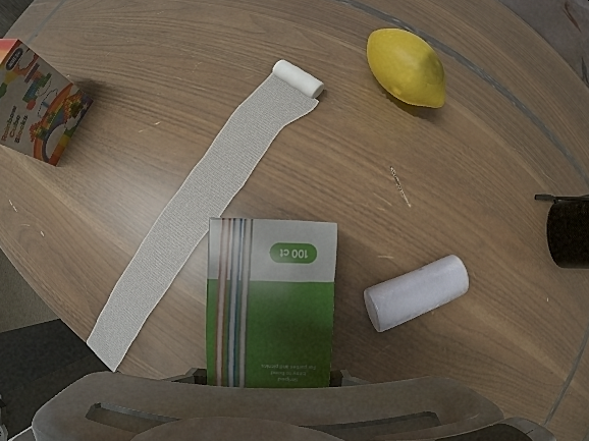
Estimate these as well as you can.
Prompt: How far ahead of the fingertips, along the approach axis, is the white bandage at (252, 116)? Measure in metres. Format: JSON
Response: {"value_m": 0.029}

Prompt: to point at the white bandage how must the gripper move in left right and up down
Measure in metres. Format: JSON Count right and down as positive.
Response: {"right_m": -0.016, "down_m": -0.208}

